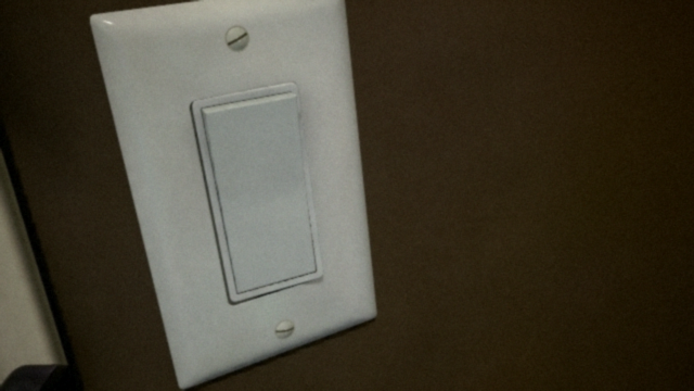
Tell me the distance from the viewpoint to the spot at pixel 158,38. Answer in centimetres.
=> Maybe 17 cm.
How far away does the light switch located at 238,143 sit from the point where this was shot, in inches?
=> Depth: 7 in.
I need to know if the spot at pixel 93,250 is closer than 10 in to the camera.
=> Yes.
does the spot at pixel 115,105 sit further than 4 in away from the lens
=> Yes.
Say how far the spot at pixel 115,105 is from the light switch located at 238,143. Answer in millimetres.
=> I get 35 mm.
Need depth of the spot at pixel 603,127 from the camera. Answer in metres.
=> The spot at pixel 603,127 sits about 0.27 m away.
